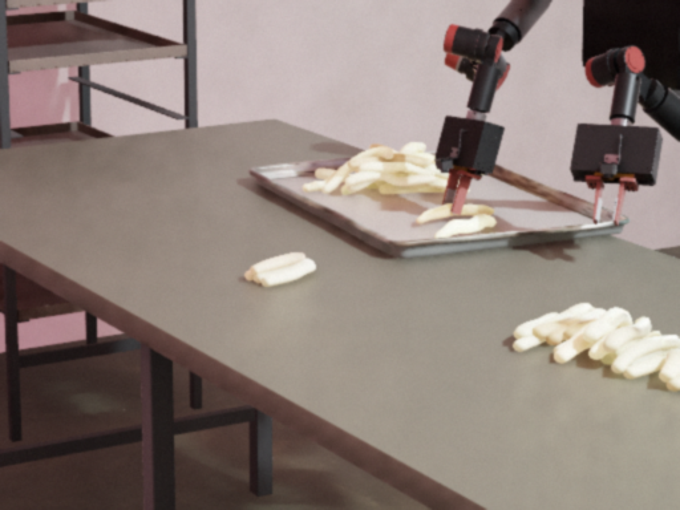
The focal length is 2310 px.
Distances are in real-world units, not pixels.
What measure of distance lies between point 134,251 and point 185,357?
0.560 meters

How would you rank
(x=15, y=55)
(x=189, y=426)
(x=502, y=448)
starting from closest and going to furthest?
(x=502, y=448), (x=189, y=426), (x=15, y=55)

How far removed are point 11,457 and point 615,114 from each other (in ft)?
5.433

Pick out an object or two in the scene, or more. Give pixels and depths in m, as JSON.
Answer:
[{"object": "rounded cream strip", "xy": [611, 340], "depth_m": 3.290}, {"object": "rounded cream stick", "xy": [267, 266], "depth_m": 3.767}, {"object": "curved cream strip", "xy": [468, 225], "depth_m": 4.043}, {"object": "slender curved strip", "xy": [423, 218], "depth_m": 4.113}]

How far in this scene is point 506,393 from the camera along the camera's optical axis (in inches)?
125.86

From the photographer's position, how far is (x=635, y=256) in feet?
12.887

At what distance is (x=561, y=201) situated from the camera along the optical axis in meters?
4.287

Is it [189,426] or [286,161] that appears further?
[189,426]

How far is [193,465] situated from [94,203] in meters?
1.244

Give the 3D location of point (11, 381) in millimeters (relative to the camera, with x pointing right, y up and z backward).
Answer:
(-788, -304, -5526)

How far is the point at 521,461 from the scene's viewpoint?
2.927 meters

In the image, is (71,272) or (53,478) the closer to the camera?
(71,272)

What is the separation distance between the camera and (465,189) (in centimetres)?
414.5

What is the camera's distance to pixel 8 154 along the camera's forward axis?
15.558 feet

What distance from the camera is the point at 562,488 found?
283.3 cm

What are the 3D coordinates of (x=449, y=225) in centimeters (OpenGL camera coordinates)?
(19.2, 5.2, -403.0)

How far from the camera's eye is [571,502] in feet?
9.134
